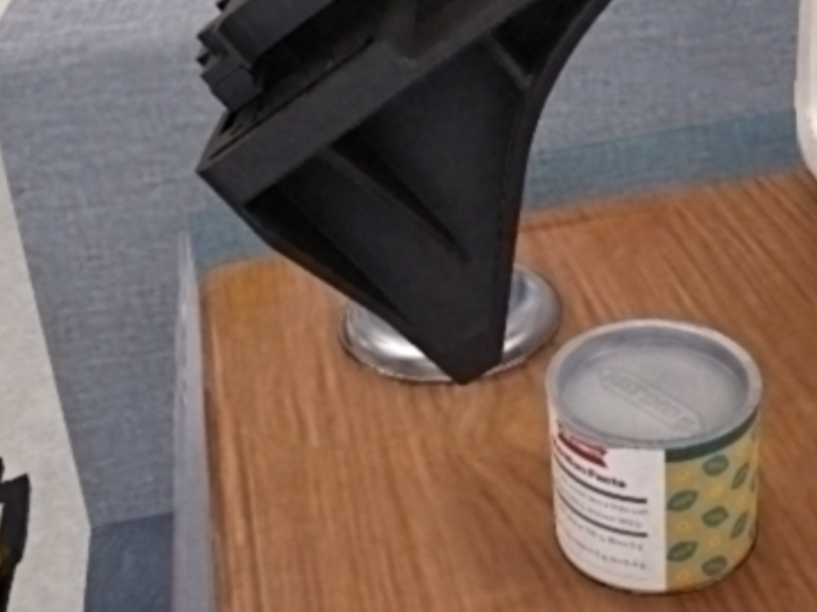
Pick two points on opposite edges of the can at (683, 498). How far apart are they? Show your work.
Actual size ≈ 6.2 cm
Endpoints: (553, 500), (755, 498)
Apparent size = √((755 − 553)² + (500 − 498)²) = 202 px
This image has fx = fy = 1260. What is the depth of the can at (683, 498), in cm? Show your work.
Distance = focal length × actual size ÷ apparent size = 1260 × 6.2 ÷ 202 = 38.7 cm
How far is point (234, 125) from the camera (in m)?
0.257
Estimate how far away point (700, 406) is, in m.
0.387
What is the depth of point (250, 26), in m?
0.258
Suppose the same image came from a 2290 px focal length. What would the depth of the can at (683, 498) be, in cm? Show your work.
Distance = focal length × actual size ÷ apparent size = 2290 × 6.2 ÷ 202 = 70.3 cm
